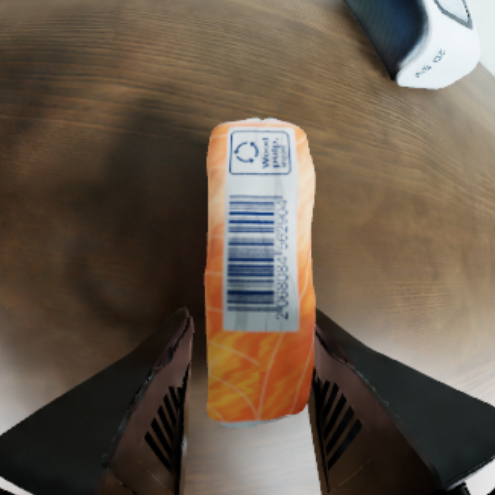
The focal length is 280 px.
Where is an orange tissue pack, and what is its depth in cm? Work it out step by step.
Location: (271, 176)
Endpoints: (205, 274), (311, 274)
Apparent size = 311 - 205 = 106 px
Actual size ≈ 2.4 cm
Distance from the camera = focal length × actual size / apparent size = 280 × 2.4 / 106 = 6.3 cm
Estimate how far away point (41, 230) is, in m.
0.087
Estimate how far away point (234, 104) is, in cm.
12.2
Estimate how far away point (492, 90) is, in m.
0.258
